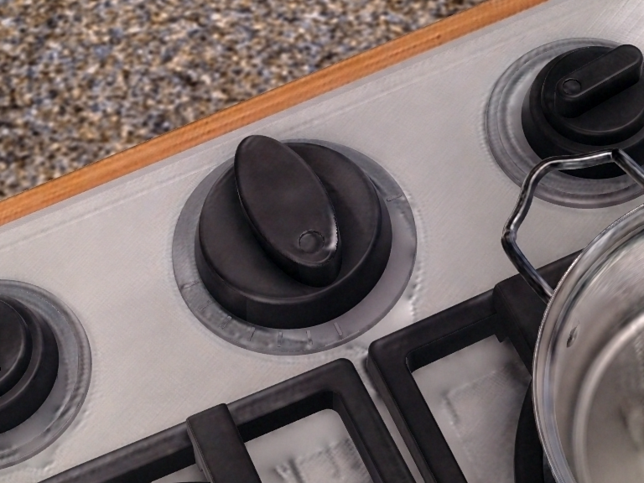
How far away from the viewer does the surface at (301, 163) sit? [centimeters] 41.1
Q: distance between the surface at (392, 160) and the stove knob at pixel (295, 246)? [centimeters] 4.8
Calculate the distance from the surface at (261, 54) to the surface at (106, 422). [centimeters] 74.0
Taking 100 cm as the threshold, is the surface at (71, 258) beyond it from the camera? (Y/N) N
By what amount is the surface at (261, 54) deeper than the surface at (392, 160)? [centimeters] 69.2
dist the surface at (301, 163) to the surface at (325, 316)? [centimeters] 3.6
